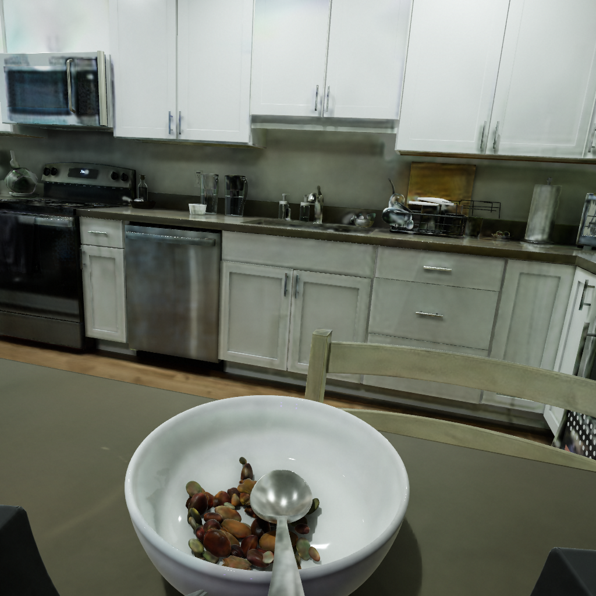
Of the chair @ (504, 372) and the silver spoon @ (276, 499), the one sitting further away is the chair.
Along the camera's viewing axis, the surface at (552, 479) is 381 millimeters out.
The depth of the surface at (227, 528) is 271 millimeters.
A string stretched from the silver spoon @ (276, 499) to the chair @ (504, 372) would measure 437 millimeters.
